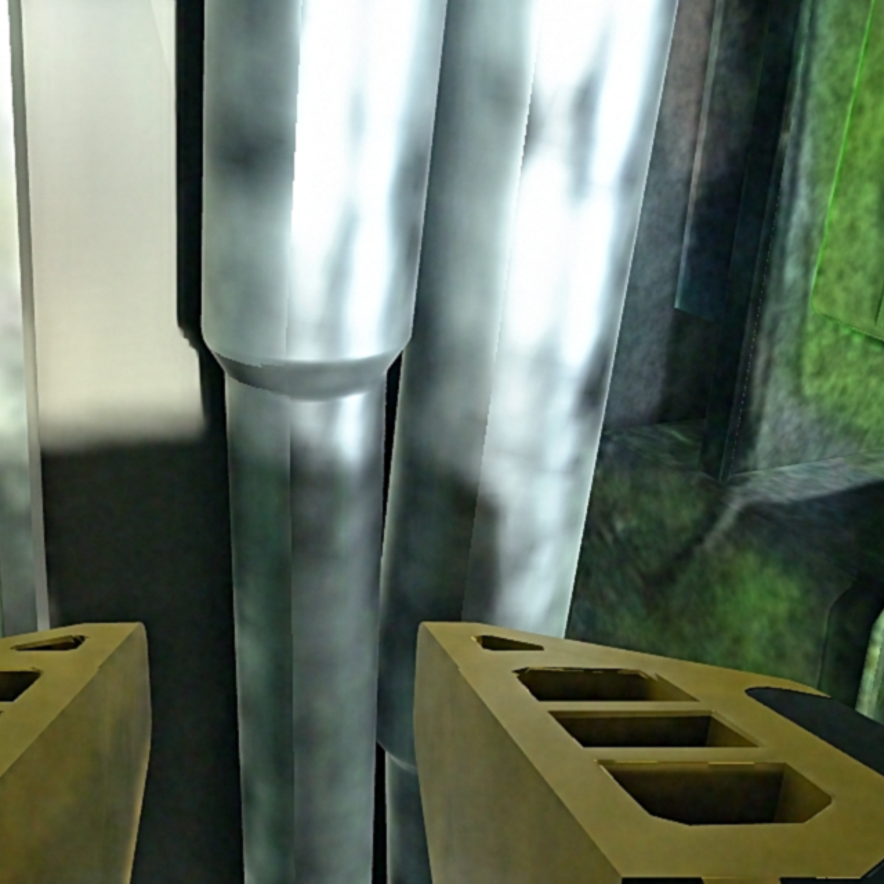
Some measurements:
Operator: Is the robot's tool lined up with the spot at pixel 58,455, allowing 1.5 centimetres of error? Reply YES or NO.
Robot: NO
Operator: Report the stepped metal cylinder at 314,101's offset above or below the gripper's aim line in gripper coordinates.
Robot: Up: 5.4 centimetres
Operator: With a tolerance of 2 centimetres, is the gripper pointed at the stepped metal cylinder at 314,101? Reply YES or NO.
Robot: NO
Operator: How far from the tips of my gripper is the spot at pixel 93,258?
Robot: Approx. 5.0 centimetres
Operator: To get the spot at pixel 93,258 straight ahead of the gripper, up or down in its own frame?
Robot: Up
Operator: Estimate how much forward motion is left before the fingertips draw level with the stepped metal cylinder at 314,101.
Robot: Approx. 1.4 centimetres
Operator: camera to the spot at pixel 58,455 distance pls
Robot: Approx. 13.5 centimetres
